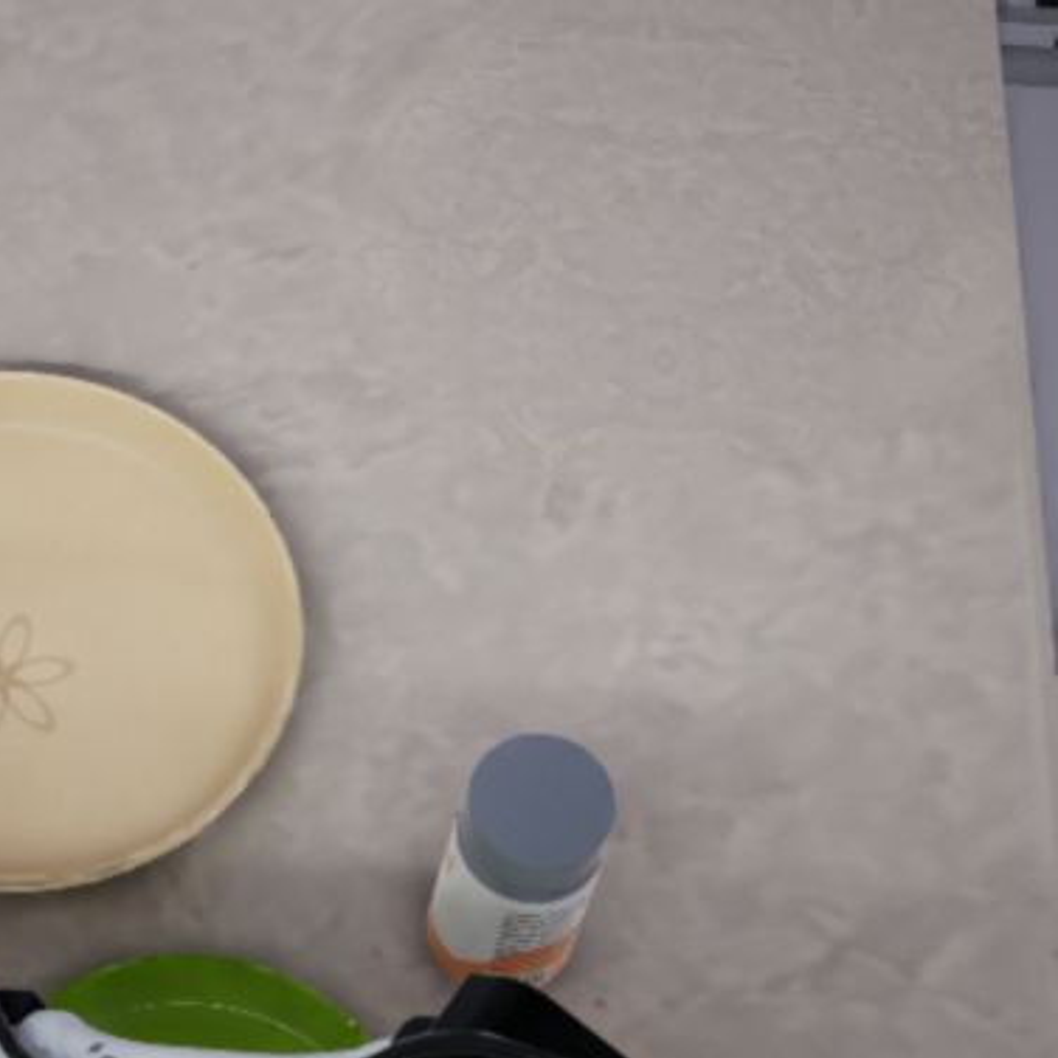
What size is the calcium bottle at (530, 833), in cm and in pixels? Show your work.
Real size ≈ 5.2 cm
Edge pixels: (513, 886), (563, 737)
Apparent size = √((563 − 513)² + (886 − 737)²) = 157 px
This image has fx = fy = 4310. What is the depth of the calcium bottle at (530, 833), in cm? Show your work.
Distance = focal length × real size ÷ apparent size = 4310 × 5.2 ÷ 157 = 142.8 cm
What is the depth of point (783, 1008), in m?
1.489
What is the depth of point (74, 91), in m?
1.647
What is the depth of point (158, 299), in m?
1.605
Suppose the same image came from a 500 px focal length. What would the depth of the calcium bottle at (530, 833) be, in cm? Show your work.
Distance = focal length × real size ÷ apparent size = 500 × 5.2 ÷ 157 = 16.6 cm
